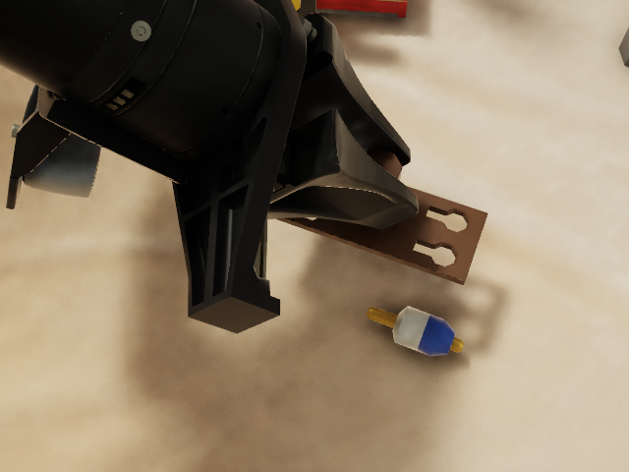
**is the camera less than 0.7 m away from the brown slotted plate at (x=381, y=243)
A: No
B: Yes**
B

**Is the distance from the camera to the white blue barrel at (x=434, y=340) greater than the distance to pixel (x=270, y=176)?
A: No
B: Yes**
B

**Could you estimate how far pixel (x=308, y=197) is from the camera?
A: 0.448 m
B: 0.284 m
C: 0.705 m
D: 0.181 m**
B

**Figure out whether pixel (x=141, y=350) or pixel (x=263, y=48) is nearer the camera.
A: pixel (x=263, y=48)
B: pixel (x=141, y=350)**
A

**is pixel (x=63, y=311) closer than 0.7 m to the camera
A: Yes
B: No**
A

**How far away does pixel (x=505, y=275) sit from the point where this was shot?
A: 0.354 m
B: 0.194 m**
A

**Depth to pixel (x=168, y=454), please.
A: 0.314 m
B: 0.194 m
C: 0.819 m
D: 0.507 m**
A

